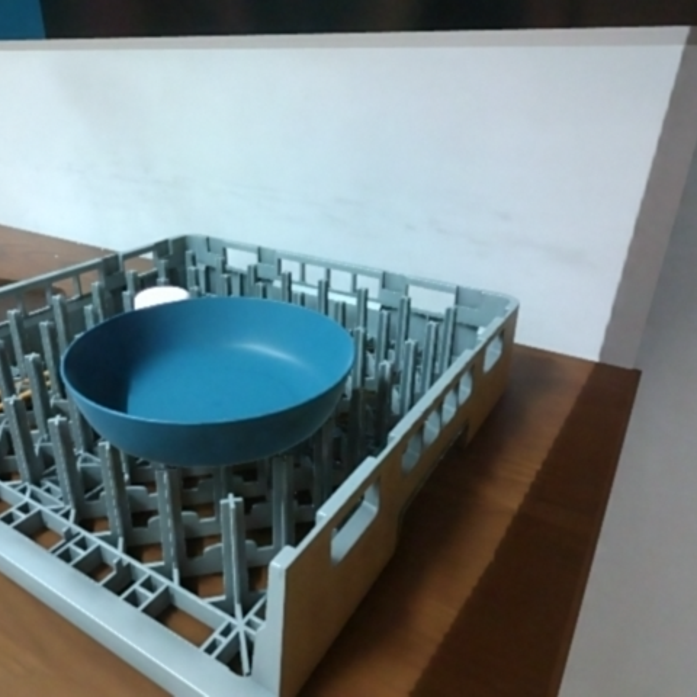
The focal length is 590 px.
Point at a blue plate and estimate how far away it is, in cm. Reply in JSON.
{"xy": [131, 366], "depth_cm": 47.1}
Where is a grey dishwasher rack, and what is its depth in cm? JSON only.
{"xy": [320, 578], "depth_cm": 32.8}
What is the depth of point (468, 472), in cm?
52.5
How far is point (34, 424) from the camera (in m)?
0.582
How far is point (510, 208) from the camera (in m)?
0.719
